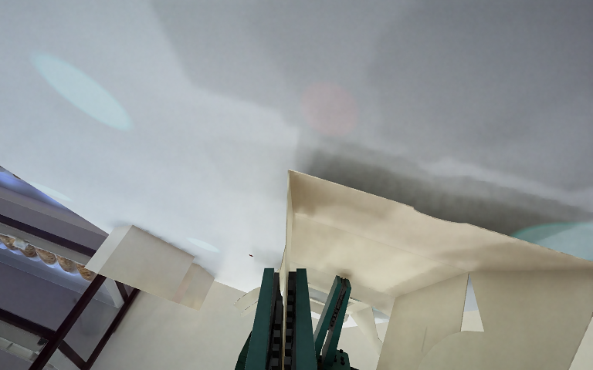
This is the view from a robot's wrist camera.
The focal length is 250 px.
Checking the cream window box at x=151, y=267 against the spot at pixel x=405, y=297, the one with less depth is the spot at pixel x=405, y=297.
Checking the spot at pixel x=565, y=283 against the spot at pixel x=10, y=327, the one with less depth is the spot at pixel x=565, y=283.
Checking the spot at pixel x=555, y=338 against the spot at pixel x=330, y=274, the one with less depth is the spot at pixel x=555, y=338.
